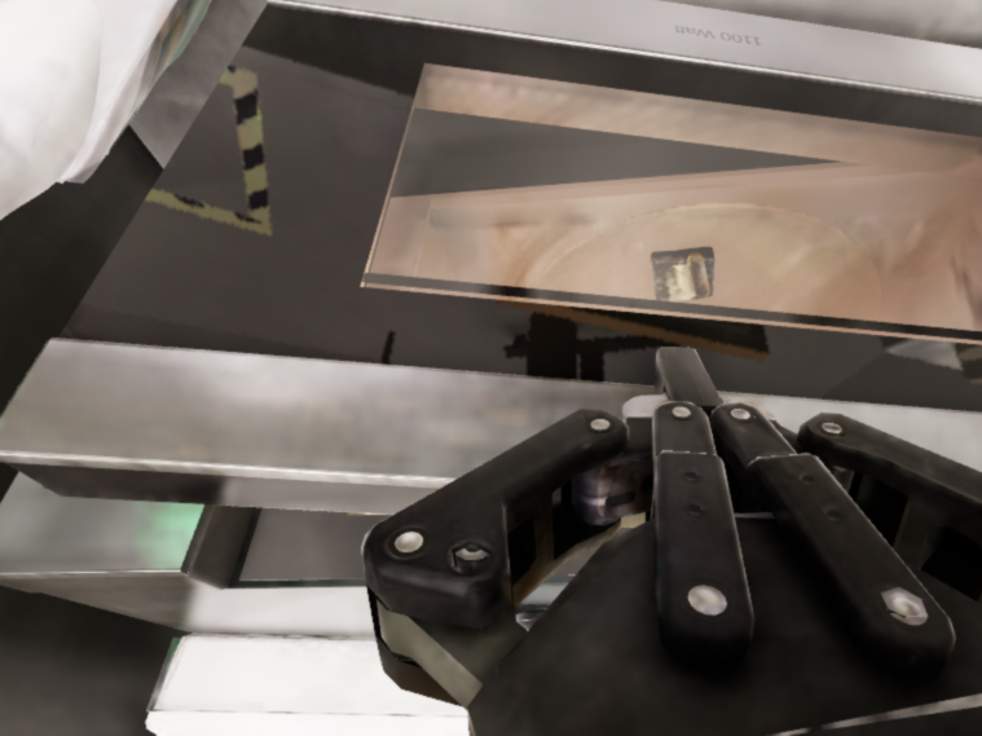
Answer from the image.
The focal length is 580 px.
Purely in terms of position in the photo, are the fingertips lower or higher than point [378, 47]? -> lower
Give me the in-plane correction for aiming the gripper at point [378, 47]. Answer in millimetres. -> left: 119 millimetres and up: 96 millimetres
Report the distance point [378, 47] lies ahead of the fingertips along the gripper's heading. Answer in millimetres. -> 147 millimetres
